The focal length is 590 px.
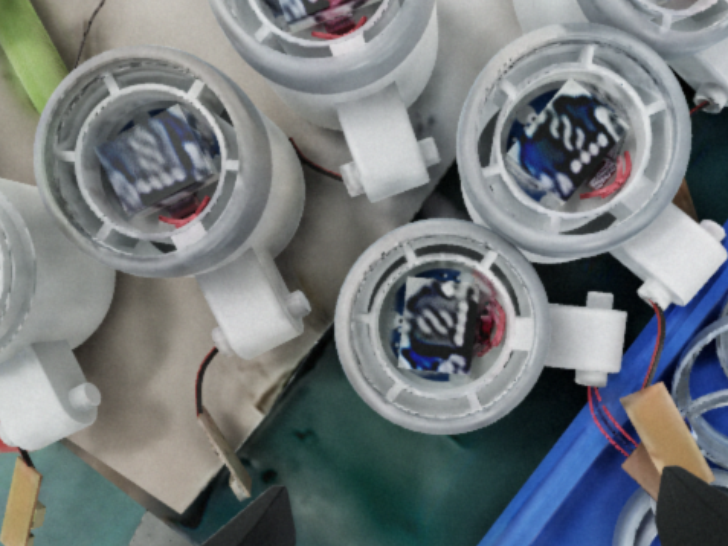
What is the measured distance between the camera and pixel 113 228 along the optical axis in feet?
0.54

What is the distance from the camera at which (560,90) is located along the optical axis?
15.2 cm

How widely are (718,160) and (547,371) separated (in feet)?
0.31

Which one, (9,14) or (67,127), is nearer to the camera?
(67,127)

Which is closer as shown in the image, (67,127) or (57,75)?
(67,127)

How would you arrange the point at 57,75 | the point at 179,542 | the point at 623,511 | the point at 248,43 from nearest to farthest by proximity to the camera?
the point at 248,43 → the point at 623,511 → the point at 57,75 → the point at 179,542

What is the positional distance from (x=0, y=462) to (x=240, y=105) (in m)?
1.07

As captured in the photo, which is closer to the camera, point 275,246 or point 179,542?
point 275,246

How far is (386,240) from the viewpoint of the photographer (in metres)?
0.16

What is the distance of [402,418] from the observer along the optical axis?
155 mm

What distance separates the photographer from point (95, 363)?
0.21m

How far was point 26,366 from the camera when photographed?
18.3cm

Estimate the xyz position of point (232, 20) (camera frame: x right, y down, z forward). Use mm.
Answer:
(-31, -62, 155)

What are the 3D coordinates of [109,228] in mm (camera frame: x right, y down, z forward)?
(-65, -11, 164)

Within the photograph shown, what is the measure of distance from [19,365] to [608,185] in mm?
176

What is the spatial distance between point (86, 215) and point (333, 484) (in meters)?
0.12

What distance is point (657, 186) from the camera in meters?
0.14

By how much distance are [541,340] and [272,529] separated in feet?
0.27

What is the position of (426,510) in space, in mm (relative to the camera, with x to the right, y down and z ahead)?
(23, 86, 205)

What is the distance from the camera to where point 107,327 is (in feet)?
0.71

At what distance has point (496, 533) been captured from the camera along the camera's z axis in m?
0.17

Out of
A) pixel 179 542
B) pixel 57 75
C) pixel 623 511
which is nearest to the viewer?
pixel 623 511

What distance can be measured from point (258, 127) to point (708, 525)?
134 mm
